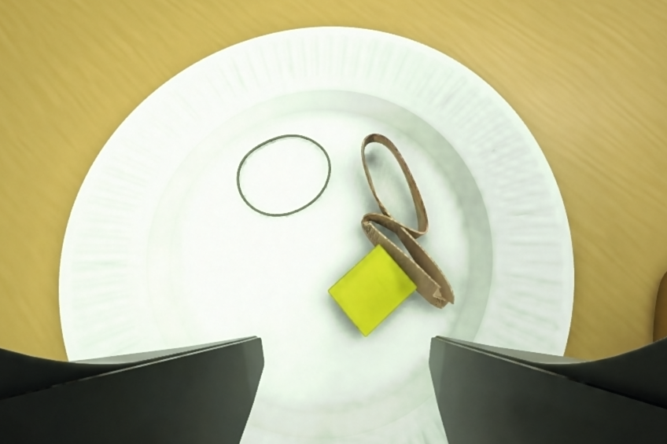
<question>Align with the yellow block: left or right?</question>
<answer>Right.</answer>
<question>Align with the rubber band at (423, 275): left or right?</question>
<answer>Right.</answer>
<question>Align with the spot at (468, 227): left or right?</question>
<answer>Right.</answer>
